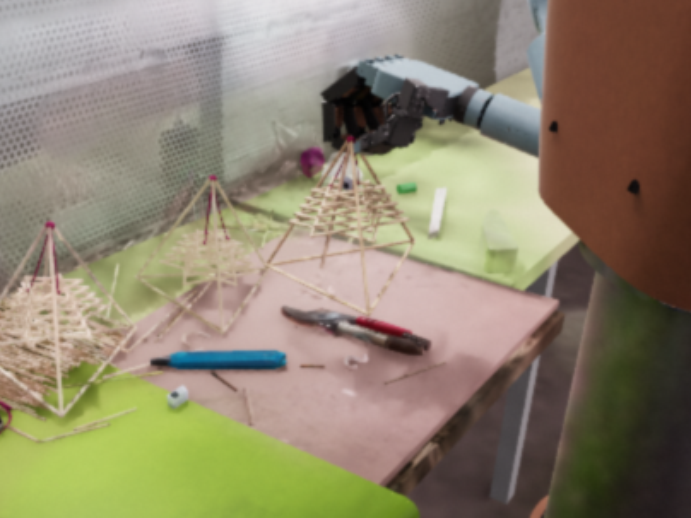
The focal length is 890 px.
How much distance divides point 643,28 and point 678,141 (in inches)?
2.46

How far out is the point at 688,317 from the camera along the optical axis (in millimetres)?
517

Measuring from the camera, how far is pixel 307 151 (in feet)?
5.507

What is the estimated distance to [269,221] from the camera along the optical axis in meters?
1.463

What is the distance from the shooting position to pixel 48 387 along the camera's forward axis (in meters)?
0.986

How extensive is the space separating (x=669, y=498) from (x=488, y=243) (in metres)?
0.803

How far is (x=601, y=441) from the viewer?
58.3 centimetres

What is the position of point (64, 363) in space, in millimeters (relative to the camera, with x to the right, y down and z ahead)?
(-333, 123, 1031)

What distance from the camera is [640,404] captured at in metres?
0.552

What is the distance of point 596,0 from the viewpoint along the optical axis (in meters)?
0.503

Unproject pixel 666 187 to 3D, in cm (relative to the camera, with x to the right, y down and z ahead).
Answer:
(15.5, -3.5, 44.8)

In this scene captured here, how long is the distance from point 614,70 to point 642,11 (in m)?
0.037

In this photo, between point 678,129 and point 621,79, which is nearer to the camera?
point 678,129

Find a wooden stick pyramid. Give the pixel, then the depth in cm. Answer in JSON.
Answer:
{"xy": [366, 200], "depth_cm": 103.5}

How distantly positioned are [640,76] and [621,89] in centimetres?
1.9

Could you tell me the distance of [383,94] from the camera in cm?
98.7
